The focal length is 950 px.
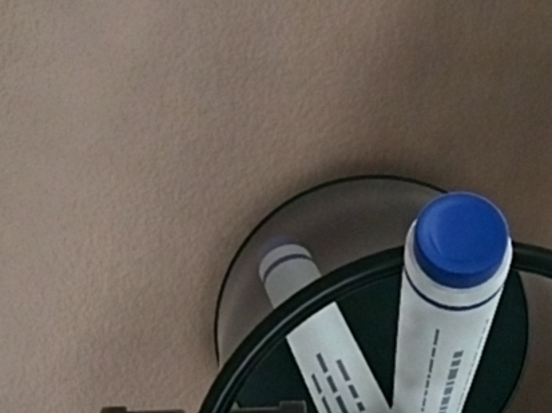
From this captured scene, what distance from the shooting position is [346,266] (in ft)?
0.474

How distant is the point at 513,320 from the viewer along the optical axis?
24.5cm

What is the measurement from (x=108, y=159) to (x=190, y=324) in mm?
48

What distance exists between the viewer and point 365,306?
24.3cm

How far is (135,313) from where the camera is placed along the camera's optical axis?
0.246 m

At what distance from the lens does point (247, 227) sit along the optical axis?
0.798 ft

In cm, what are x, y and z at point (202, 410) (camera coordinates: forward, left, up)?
(14.7, 1.1, -3.2)

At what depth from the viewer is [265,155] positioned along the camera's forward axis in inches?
9.46

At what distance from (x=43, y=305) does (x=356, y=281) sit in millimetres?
126

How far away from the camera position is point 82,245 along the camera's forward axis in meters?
0.243

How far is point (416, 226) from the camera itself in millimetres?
117

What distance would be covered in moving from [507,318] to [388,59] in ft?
0.240

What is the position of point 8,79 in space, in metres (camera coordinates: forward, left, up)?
(0.236, 0.067, 0.032)
